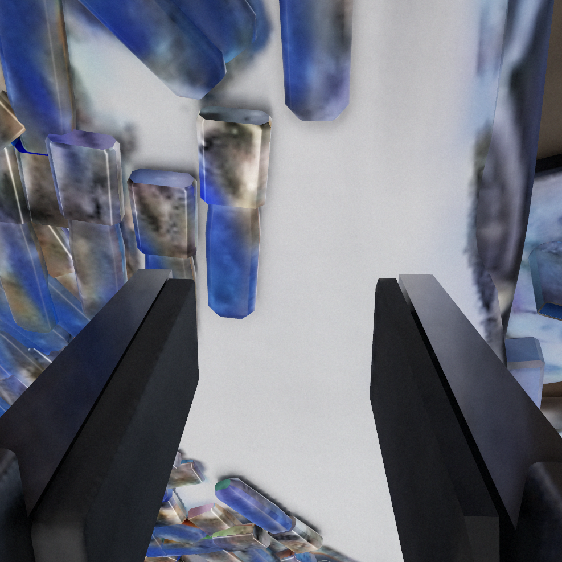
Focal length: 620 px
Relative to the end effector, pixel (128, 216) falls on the left.
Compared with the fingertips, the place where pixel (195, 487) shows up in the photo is lower.
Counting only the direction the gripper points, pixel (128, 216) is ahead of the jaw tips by 6 cm.
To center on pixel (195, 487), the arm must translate left.
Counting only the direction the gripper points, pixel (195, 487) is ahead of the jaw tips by 11 cm.
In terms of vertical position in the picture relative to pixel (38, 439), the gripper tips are further up.
